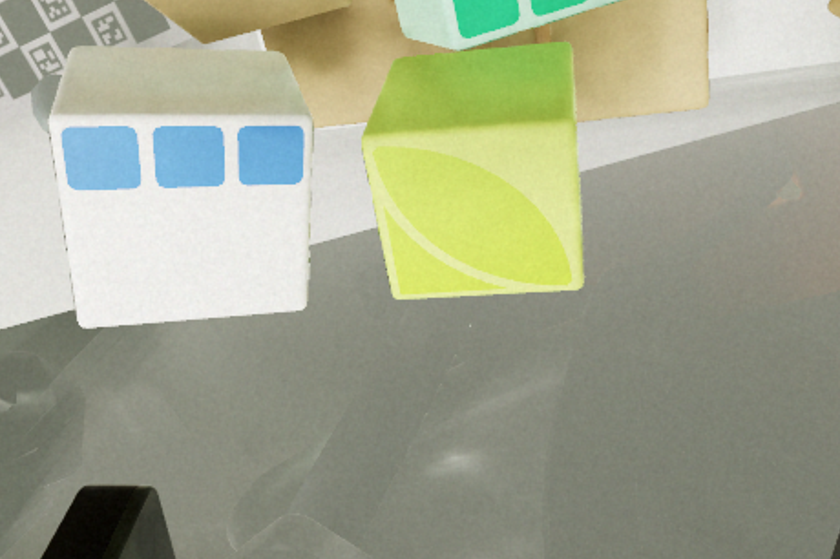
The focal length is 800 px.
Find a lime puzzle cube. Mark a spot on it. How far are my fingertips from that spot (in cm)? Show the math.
Where the fingertips would meet: pixel (501, 503), depth ≈ 8.8 cm
Lime puzzle cube: pixel (483, 123), depth ≈ 20.3 cm
Forward = object depth − fingertip depth = 20.3 − 8.8 = 11.5 cm
Right of the fingertips ≈ 0.2 cm
Down from the fingertips ≈ -6.6 cm
Straight-line distance = √(forward² + right² + down²) = √(11.5² + 0.2² + (-6.6)²) = 13.3 cm
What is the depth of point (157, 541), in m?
0.08
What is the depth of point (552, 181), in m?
0.21
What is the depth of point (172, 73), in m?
0.20
